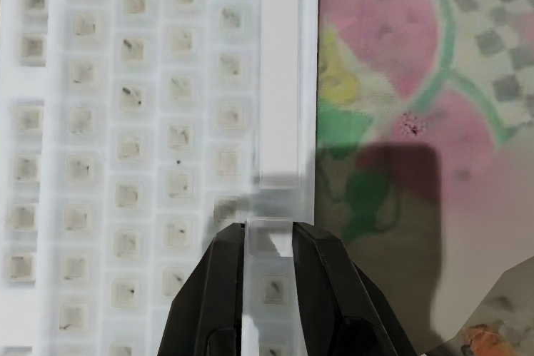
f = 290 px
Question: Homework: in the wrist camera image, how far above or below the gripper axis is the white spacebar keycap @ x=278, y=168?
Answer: 0.017m up.

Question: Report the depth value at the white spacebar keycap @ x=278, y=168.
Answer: About 0.115m.

